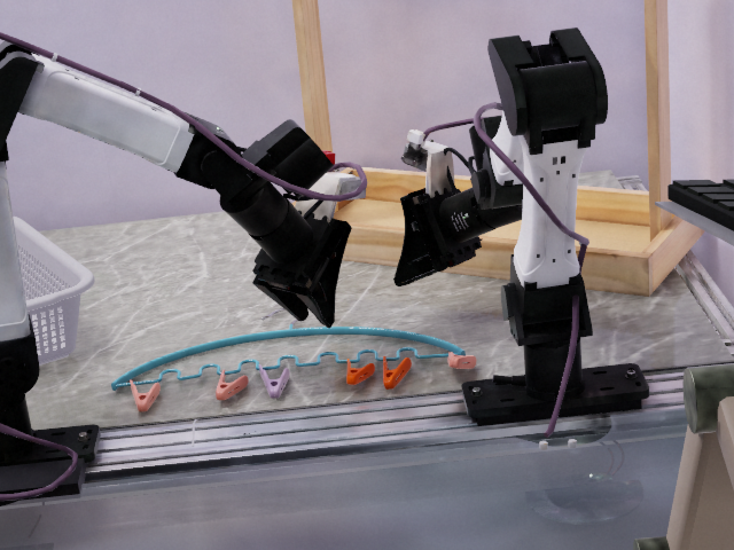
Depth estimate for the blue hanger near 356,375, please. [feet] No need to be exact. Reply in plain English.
Maybe 6 ft.
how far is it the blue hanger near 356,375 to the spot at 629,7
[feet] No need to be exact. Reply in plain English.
I get 3 ft.
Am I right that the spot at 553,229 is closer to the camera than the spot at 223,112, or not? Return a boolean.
True
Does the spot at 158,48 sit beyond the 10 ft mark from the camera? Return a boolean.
False
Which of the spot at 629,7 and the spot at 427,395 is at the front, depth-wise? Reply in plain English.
The closer one is the spot at 427,395.
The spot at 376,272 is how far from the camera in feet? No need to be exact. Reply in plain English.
About 7 ft.
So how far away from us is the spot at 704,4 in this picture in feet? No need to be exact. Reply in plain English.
Around 7 ft.
